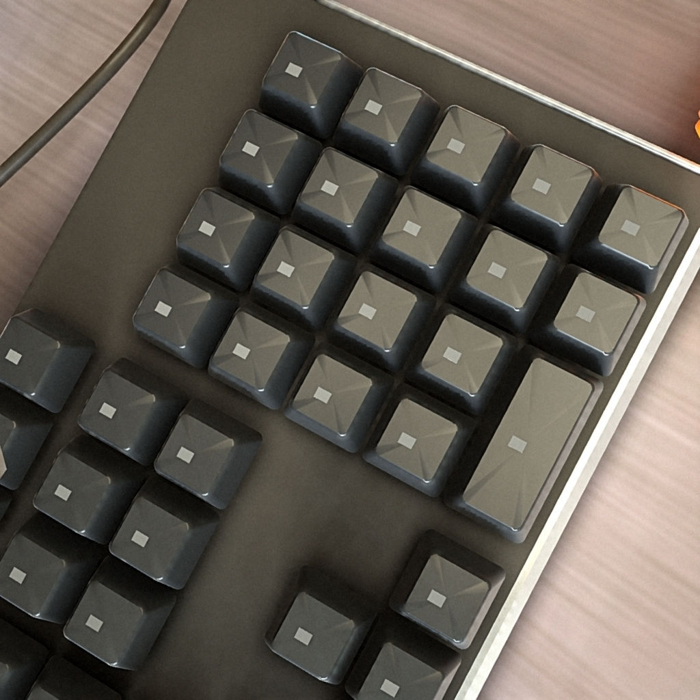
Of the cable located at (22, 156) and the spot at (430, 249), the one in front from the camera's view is the spot at (430, 249).
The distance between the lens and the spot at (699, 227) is 17.3 centimetres.
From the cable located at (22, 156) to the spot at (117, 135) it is 2.6 centimetres.
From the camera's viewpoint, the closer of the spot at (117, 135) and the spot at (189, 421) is the spot at (189, 421).
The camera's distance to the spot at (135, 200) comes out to 19.0 centimetres.
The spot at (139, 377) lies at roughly 17.4 centimetres from the camera.
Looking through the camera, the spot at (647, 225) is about 16.0 centimetres away.
